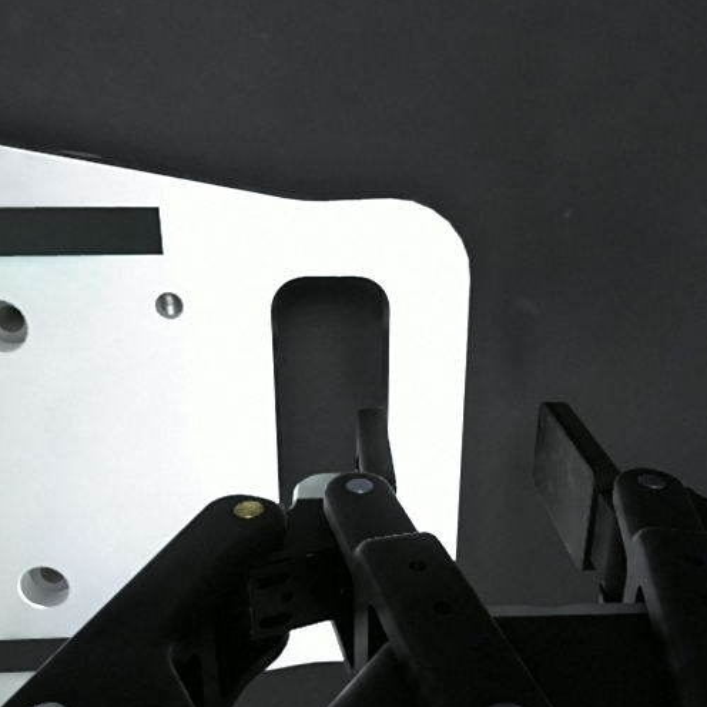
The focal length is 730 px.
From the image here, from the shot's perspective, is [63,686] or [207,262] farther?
[207,262]

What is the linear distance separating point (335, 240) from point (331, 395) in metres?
0.049

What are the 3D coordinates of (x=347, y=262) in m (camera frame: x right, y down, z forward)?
(-0.001, -0.021, 0.167)

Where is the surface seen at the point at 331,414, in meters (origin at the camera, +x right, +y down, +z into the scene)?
(-0.006, 0.017, 0.199)

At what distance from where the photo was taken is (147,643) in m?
0.089

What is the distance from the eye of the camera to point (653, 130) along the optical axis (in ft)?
0.592

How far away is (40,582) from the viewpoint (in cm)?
19.6

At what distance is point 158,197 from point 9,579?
10.7 cm

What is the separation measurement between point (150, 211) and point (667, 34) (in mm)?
127

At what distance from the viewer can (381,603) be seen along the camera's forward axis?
0.092 meters

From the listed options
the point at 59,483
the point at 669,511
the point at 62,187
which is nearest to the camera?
the point at 669,511

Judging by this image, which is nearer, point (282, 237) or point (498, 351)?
point (282, 237)

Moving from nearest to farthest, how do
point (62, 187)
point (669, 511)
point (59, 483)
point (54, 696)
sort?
point (54, 696) < point (669, 511) < point (62, 187) < point (59, 483)

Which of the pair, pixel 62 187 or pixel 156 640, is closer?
pixel 156 640

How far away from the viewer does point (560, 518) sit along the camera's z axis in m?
0.153

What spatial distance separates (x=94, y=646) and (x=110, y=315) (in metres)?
0.094

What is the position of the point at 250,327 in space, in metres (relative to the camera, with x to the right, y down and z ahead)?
(-0.024, -0.006, 0.171)

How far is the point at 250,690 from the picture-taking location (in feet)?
0.744

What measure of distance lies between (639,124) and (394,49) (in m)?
0.063

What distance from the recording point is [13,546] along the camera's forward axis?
18.5cm

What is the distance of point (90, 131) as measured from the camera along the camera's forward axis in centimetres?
17.5

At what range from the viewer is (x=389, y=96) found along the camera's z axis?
0.575 ft

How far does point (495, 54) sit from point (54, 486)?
0.149 m
